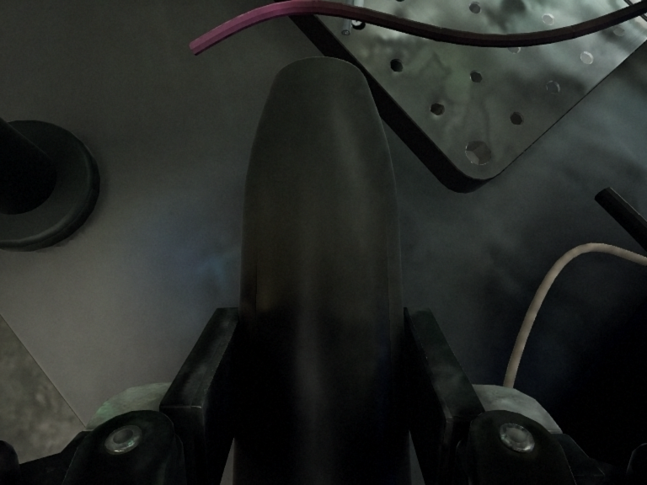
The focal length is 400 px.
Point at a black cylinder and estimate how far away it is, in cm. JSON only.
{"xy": [346, 262], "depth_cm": 8.0}
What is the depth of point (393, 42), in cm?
17.3
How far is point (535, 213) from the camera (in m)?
0.182
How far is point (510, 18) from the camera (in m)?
0.184
